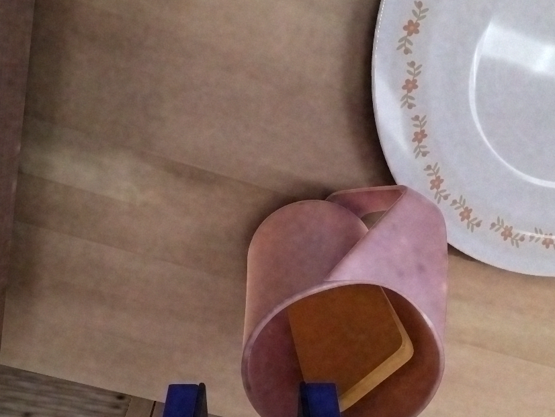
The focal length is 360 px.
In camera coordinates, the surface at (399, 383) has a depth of 0.16m.
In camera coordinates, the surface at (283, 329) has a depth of 0.21m.
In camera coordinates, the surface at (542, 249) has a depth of 0.23m.
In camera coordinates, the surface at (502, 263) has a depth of 0.22m.
